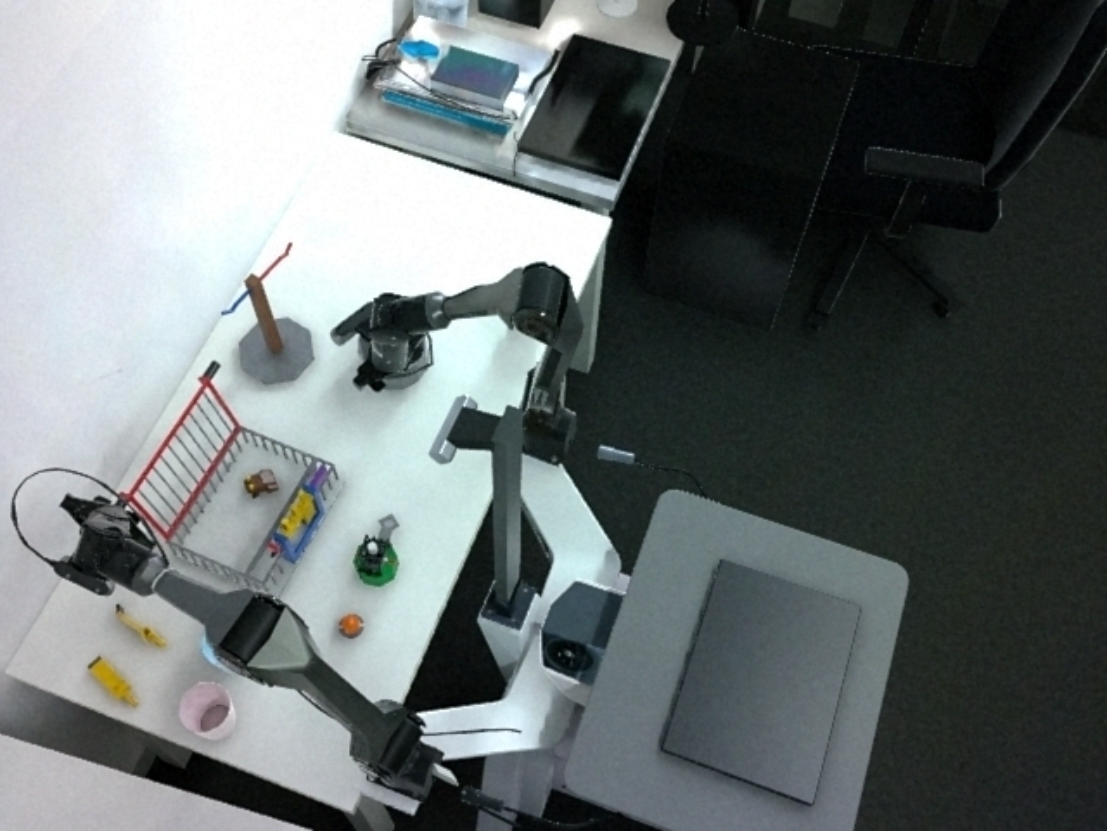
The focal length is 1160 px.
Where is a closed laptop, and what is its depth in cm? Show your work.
Pixel: (755, 658)
Endpoints: (736, 778), (797, 585)
Apparent size = √((797 − 736)² + (778 − 585)²) = 202 px
True size ≈ 31.7 cm
Depth = focal length × true size ÷ apparent size = 1160 × 31.7 ÷ 202 = 182.0 cm
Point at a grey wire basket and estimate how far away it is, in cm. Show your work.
Pixel: (230, 535)
Endpoints: (166, 438), (312, 538)
Apparent size = √((312 − 166)² + (538 − 438)²) = 177 px
True size ≈ 28.9 cm
Depth = focal length × true size ÷ apparent size = 1160 × 28.9 ÷ 177 = 189.4 cm
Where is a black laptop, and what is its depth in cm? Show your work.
Pixel: (592, 135)
Endpoints: (546, 85), (643, 127)
Apparent size = √((643 − 546)² + (127 − 85)²) = 106 px
True size ≈ 22.6 cm
Depth = focal length × true size ÷ apparent size = 1160 × 22.6 ÷ 106 = 247.3 cm
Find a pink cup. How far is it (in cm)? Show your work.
Pixel: (210, 705)
Endpoints: (178, 710), (234, 710)
Apparent size = 234 − 178 = 56 px
True size ≈ 8.4 cm
Depth = focal length × true size ÷ apparent size = 1160 × 8.4 ÷ 56 = 174.0 cm
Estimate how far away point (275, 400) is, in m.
2.053
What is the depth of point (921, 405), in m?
2.953
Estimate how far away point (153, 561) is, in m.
1.486
